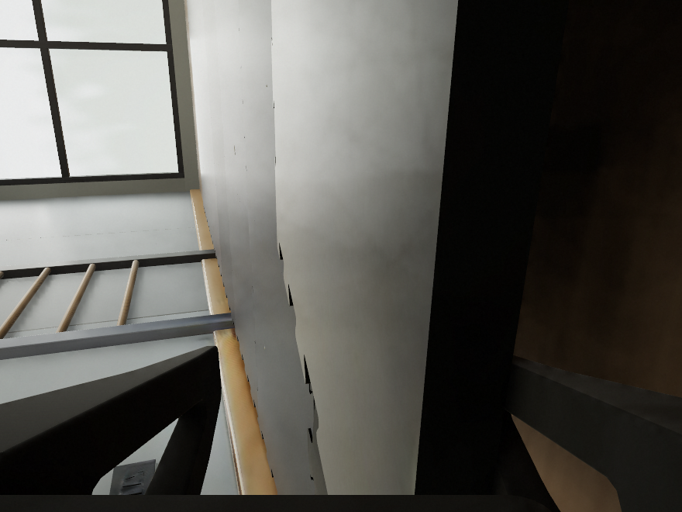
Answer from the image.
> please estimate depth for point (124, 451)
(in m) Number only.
0.070
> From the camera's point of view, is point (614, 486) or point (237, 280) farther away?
point (237, 280)
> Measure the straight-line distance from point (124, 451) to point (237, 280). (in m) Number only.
1.273
